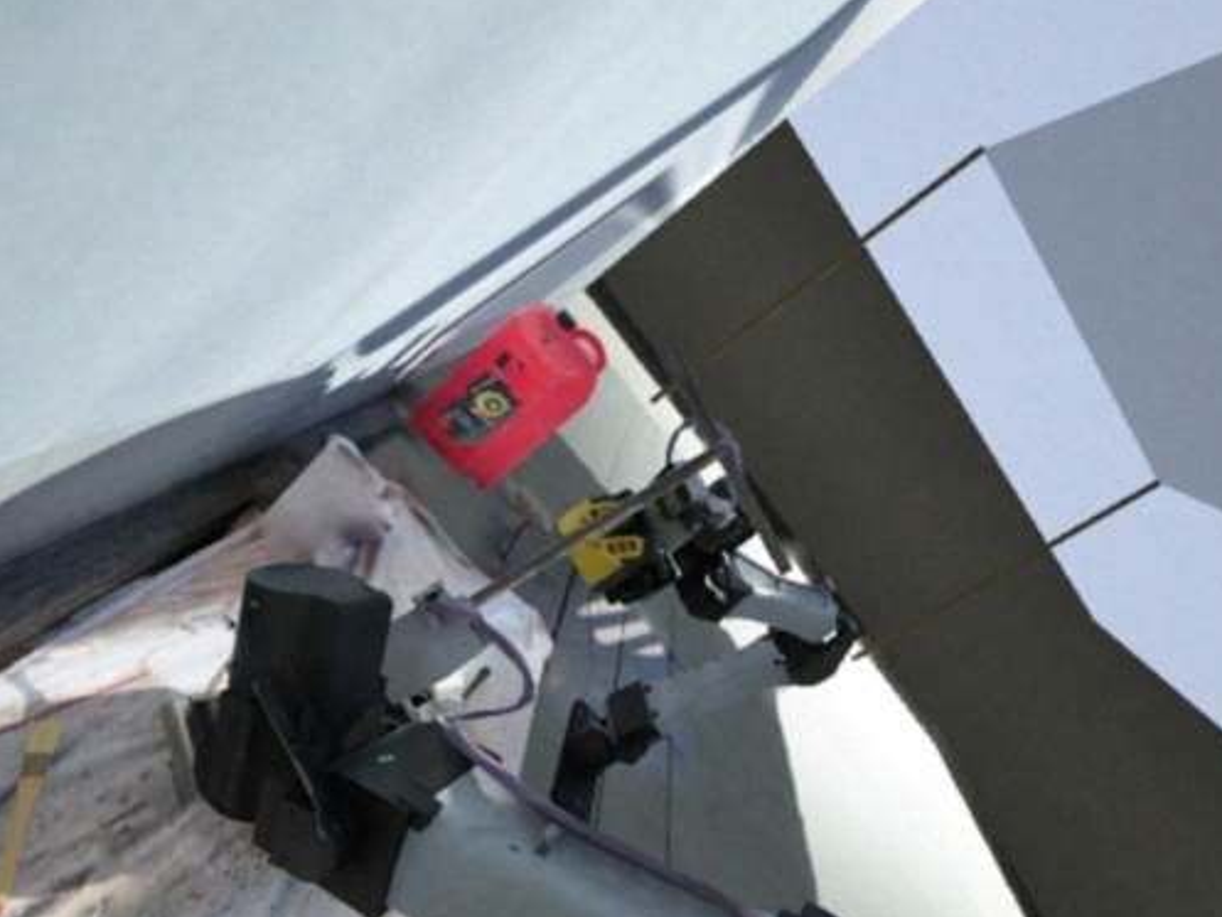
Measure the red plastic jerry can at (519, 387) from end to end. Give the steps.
Real size: about 33.9 cm
Edge pixels: (443, 459), (581, 329)
Apparent size = sqrt((581 - 443)^2 + (459 - 329)^2) = 190 px
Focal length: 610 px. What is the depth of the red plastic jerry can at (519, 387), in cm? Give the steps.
Distance from the camera = focal length * real size / apparent size = 610 * 33.9 / 190 = 108.8 cm
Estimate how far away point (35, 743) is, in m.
0.408
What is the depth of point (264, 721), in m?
0.306
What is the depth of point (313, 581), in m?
0.326
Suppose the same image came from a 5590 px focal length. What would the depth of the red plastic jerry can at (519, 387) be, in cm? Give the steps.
Distance from the camera = focal length * real size / apparent size = 5590 * 33.9 / 190 = 997.4 cm
